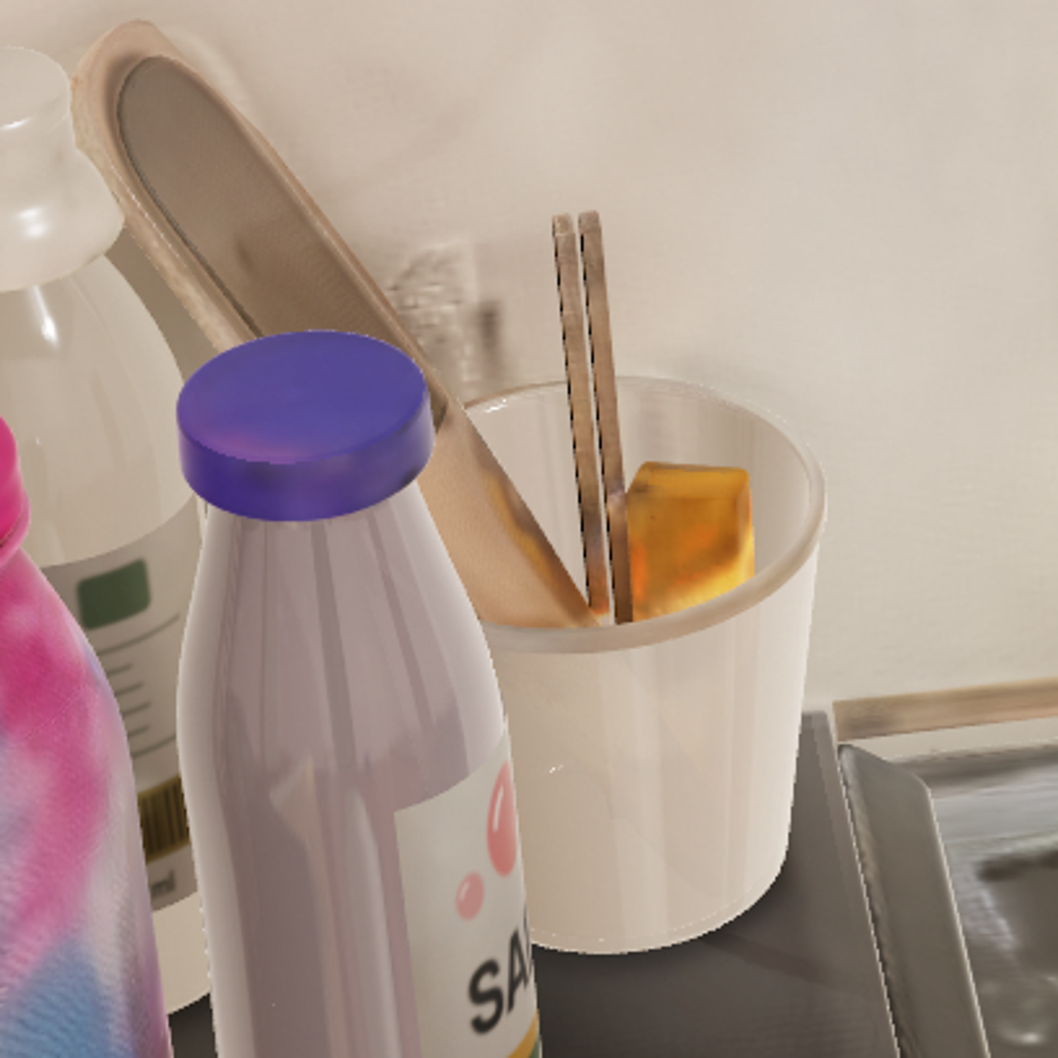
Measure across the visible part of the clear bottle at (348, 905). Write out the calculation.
Actual size ≈ 6.4 cm
Endpoints: (202, 921), (523, 887)
Size in pixels = √((523 − 202)² + (921 − 887)²) = 323 px
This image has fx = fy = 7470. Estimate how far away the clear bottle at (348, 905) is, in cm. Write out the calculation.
Distance = focal length × actual size / size in pixels = 7470 × 6.4 / 323 = 148.0 cm
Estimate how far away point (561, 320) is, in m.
1.59
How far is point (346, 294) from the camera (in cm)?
159.3
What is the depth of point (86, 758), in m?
1.46
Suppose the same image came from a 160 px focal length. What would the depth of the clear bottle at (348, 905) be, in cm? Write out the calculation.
Distance = focal length × actual size / size in pixels = 160 × 6.4 / 323 = 3.2 cm
